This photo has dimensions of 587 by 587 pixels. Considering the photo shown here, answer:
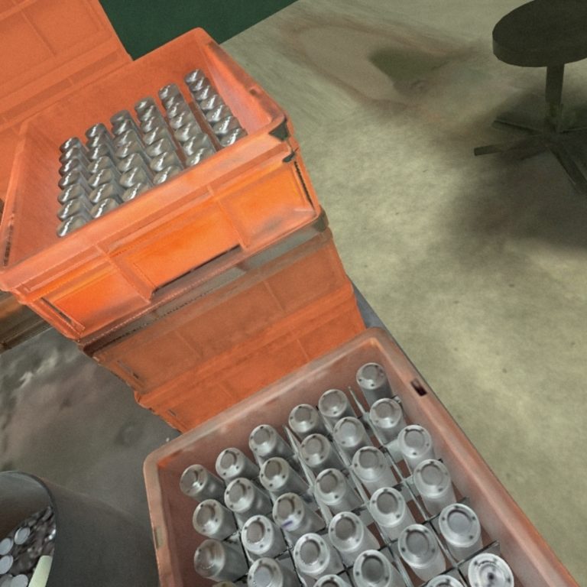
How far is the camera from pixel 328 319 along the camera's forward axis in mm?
584

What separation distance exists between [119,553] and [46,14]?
71.5 centimetres

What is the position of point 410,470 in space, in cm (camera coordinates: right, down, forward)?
(12.4, 18.8, 48.1)

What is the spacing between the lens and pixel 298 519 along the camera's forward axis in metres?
0.439

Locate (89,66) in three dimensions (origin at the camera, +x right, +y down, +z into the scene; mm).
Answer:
(-317, -353, 703)

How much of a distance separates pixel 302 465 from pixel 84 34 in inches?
26.97

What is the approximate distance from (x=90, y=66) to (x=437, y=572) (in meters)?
0.808

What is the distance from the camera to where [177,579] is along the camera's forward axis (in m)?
0.414

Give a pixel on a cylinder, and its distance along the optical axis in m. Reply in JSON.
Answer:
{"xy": [333, 497], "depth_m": 0.441}

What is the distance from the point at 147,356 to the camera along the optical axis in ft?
1.776

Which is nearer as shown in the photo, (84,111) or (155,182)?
(155,182)

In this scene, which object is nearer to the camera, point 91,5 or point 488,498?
point 488,498

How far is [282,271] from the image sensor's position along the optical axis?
20.97 inches

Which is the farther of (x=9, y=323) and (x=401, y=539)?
(x=9, y=323)

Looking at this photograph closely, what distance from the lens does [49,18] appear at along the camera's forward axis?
0.651 metres

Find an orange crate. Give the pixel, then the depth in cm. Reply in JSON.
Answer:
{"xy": [197, 331], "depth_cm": 54.5}

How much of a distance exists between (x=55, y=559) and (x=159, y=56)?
654 mm

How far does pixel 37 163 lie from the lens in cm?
61.1

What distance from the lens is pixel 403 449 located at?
0.447 m
